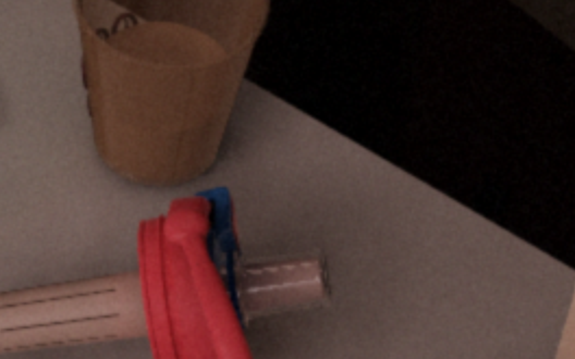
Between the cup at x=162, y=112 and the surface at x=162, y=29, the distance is 0.07 m.
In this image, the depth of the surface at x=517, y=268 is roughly 1.27 m.
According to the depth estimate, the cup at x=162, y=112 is 1.22 m from the camera.
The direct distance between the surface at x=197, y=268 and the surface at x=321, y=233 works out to 0.16 m.
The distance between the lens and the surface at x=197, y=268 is 1.12 m.
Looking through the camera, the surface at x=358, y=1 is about 1.73 m away.
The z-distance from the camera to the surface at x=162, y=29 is 1.28 m.
